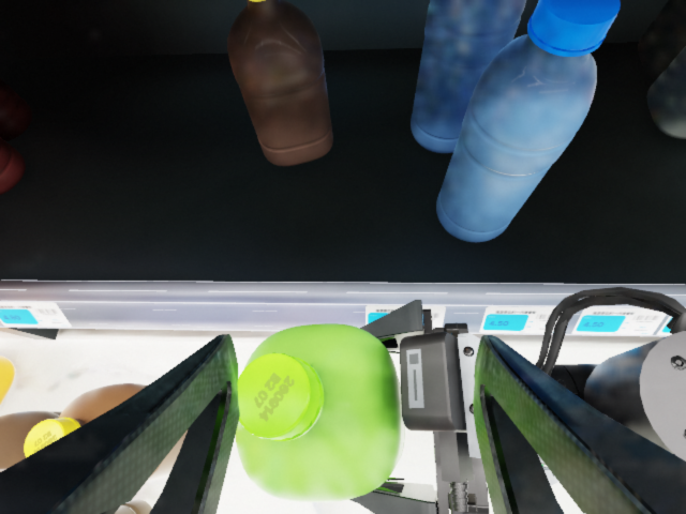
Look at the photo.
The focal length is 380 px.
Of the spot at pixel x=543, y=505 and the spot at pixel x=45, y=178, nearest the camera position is the spot at pixel x=543, y=505.
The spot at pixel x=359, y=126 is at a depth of 48.8 cm.
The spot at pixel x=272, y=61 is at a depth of 33.4 cm.
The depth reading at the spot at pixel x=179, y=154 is 48.6 cm.
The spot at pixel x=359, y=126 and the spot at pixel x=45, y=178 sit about 40.4 cm from each other.
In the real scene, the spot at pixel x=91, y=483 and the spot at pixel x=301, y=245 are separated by 37.9 cm, point to point.
